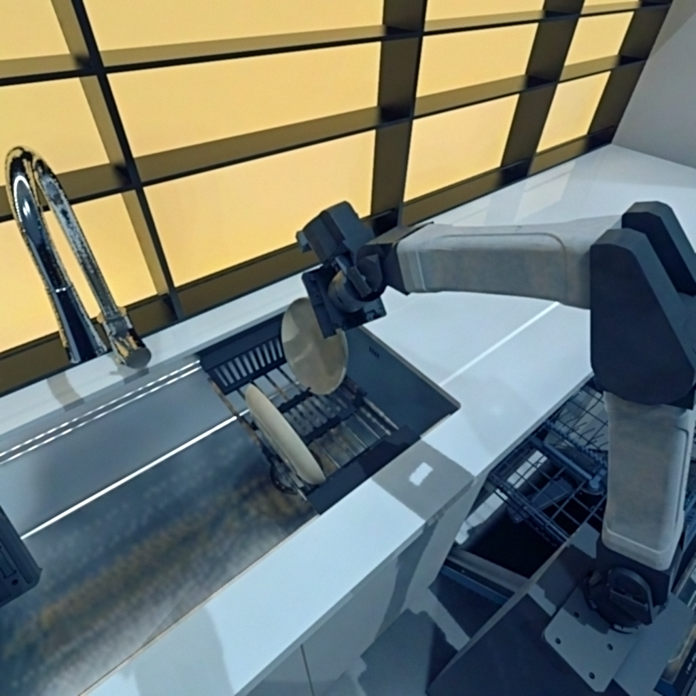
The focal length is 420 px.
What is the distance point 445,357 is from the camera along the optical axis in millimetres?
802

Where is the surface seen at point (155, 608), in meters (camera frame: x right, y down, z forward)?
(-0.317, 0.430, 0.692)

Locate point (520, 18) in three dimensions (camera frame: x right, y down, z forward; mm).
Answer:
(417, -798, 1017)

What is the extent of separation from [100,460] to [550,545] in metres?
0.997

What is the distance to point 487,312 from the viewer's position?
90.3 centimetres

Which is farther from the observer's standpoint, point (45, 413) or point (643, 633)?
point (45, 413)

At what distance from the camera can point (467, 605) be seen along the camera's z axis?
1247mm

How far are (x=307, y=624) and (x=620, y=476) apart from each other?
371 millimetres

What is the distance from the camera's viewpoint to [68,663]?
0.637 metres

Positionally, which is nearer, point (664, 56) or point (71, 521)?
point (71, 521)

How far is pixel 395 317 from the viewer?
0.882 m

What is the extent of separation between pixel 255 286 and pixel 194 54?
43.1 cm

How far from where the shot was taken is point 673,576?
16.09 inches

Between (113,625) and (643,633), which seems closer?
(643,633)

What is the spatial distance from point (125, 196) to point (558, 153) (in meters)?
1.524

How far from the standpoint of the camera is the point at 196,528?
78.8 centimetres

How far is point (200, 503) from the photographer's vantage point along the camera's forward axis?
82.3 centimetres
